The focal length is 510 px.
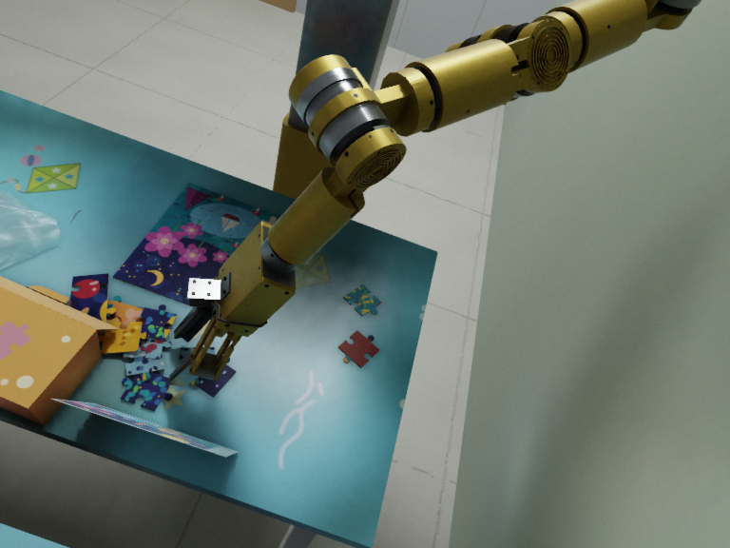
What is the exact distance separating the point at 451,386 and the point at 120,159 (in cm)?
116.9

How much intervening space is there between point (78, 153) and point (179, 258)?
0.284 metres

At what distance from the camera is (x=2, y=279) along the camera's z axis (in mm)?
657

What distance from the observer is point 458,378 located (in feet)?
5.442

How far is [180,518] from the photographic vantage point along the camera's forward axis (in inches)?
47.66

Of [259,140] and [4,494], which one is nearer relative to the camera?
[4,494]

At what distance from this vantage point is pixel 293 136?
1.055m

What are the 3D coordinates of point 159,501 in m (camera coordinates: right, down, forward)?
(-0.494, 0.546, 1.222)

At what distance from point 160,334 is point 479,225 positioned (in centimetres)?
170.4

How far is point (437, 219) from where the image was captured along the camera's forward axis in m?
2.136

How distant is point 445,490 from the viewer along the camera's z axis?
55.62 inches

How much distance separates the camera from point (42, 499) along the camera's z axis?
1.167 m

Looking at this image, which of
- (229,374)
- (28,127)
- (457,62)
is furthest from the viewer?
(28,127)

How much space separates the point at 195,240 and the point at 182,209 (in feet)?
0.227

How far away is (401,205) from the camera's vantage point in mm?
2133

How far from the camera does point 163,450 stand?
1.956 ft

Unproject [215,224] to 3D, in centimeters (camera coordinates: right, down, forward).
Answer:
(-24.4, -8.1, 83.2)

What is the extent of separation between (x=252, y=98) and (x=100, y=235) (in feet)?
5.781

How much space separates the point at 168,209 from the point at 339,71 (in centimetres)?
49.6

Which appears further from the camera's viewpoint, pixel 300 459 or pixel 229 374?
pixel 229 374

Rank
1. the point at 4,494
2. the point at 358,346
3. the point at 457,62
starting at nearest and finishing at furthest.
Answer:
the point at 457,62 < the point at 358,346 < the point at 4,494

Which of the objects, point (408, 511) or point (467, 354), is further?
point (467, 354)

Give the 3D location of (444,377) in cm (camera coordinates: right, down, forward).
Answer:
(25.7, 33.3, 164.7)
